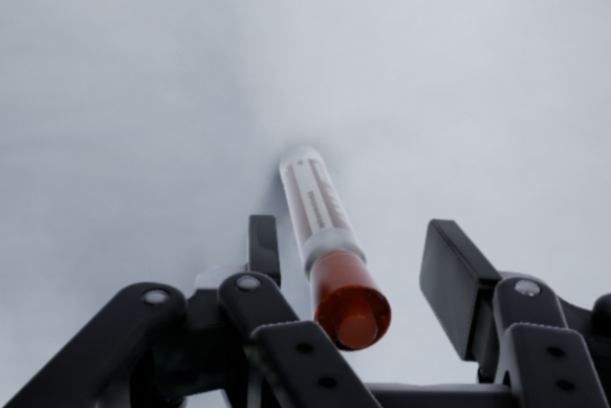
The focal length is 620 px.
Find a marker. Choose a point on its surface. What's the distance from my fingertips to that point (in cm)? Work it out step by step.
Where the fingertips would meet: at (347, 246), depth ≈ 17.5 cm
Marker: at (320, 229), depth ≈ 17.3 cm
Ahead = object depth - fingertip depth = 17.3 - 17.5 = -0.2 cm
Right of the fingertips ≈ -0.8 cm
Down from the fingertips ≈ -0.5 cm
Straight-line distance = √(ahead² + right² + down²) = √((-0.2)² + (-0.8)² + (-0.5)²) = 1.0 cm
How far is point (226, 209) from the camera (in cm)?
25.6
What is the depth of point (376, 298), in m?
0.146
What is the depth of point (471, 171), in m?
0.254
